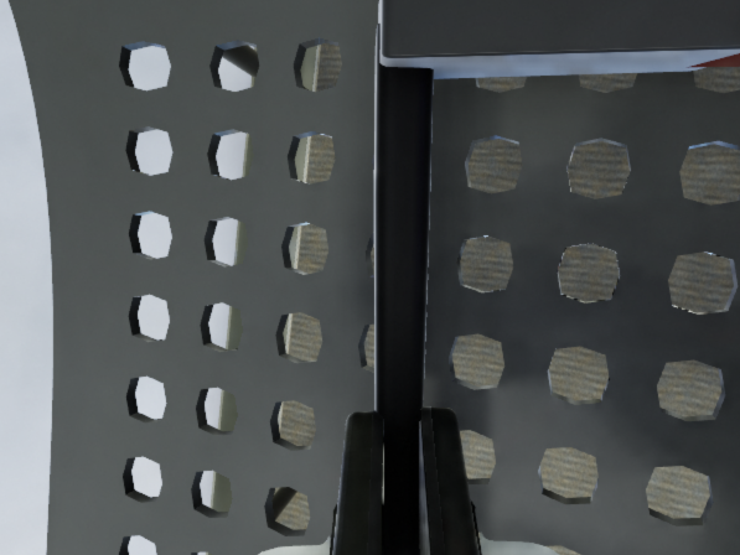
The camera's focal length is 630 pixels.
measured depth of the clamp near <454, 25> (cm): 8.4
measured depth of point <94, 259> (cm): 17.5
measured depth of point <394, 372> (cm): 10.4
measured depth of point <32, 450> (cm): 36.3
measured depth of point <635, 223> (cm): 13.0
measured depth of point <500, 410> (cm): 14.1
